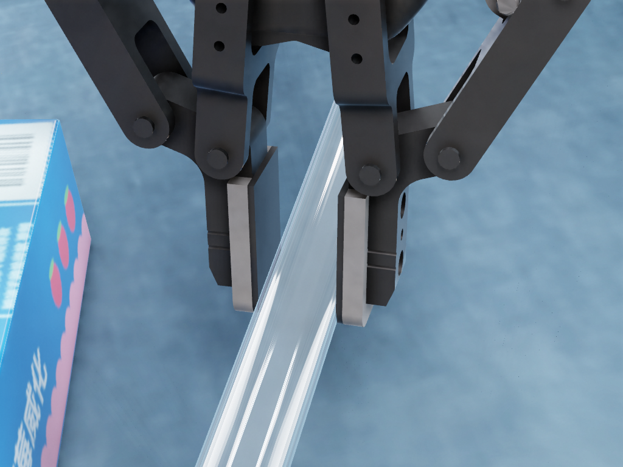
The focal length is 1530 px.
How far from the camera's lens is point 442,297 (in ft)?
1.47

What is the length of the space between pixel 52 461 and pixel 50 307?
1.65 inches

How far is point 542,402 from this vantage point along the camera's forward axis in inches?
16.36

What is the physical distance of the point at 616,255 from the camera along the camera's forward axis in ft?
1.50

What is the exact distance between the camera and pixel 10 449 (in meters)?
0.36

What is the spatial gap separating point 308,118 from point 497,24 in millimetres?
180

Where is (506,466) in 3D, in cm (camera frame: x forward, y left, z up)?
(39.9, -5.1, -6.1)

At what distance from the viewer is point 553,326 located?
437mm

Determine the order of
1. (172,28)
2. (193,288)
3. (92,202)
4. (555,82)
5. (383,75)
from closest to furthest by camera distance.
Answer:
(383,75), (193,288), (92,202), (555,82), (172,28)

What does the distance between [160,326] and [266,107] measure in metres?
0.10

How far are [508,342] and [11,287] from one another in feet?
0.46

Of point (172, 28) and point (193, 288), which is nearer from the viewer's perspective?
point (193, 288)

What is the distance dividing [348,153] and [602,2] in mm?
244

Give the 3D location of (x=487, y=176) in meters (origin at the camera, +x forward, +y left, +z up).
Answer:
(0.489, -0.056, 0.018)

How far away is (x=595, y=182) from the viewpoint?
48.4 centimetres

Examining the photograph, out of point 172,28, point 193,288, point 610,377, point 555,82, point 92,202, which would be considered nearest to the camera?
point 610,377

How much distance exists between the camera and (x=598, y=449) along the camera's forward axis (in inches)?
15.83

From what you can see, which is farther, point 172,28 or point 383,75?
point 172,28

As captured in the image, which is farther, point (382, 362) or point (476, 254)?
point (476, 254)

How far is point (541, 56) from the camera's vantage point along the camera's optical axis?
326 millimetres

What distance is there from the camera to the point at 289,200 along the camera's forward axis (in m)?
0.48

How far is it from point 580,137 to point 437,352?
0.11 metres

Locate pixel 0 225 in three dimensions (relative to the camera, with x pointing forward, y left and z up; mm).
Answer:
(405, 83, 2)
